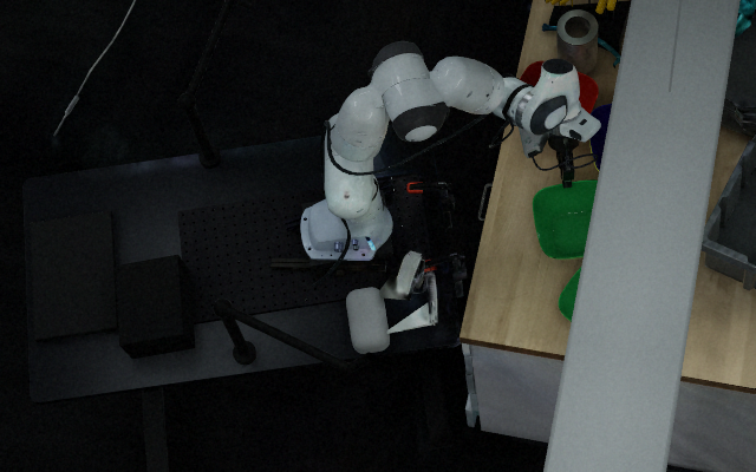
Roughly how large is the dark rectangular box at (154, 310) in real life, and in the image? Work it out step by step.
True span ≈ 23.0 cm
Opposite edges: (150, 259), (158, 355)
Span in pixels = √((158 − 150)² + (355 − 259)²) = 96 px
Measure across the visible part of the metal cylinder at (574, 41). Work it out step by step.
True span ≈ 10.0 cm
Opposite edges: (556, 41), (597, 41)
Span in pixels = 597 − 556 = 41 px
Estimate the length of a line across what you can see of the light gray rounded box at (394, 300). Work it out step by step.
True span ≈ 22.9 cm
Opposite edges: (348, 323), (435, 281)
Span in pixels = √((435 − 348)² + (323 − 281)²) = 97 px
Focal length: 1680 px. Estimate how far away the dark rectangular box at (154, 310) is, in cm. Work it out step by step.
Depth = focal length × true span / span in pixels = 1680 × 23.0 / 96 = 402.5 cm
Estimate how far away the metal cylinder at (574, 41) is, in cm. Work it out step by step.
Depth = focal length × true span / span in pixels = 1680 × 10.0 / 41 = 409.8 cm
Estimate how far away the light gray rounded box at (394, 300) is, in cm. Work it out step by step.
Depth = focal length × true span / span in pixels = 1680 × 22.9 / 97 = 396.6 cm
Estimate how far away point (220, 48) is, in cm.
540.3
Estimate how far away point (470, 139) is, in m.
5.178
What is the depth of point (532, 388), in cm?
427.1
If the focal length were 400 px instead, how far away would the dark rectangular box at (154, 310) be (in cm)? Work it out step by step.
Depth = focal length × true span / span in pixels = 400 × 23.0 / 96 = 95.8 cm
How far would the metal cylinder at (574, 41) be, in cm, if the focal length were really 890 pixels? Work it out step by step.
Depth = focal length × true span / span in pixels = 890 × 10.0 / 41 = 217.1 cm
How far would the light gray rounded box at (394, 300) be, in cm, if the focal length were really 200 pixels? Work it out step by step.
Depth = focal length × true span / span in pixels = 200 × 22.9 / 97 = 47.2 cm
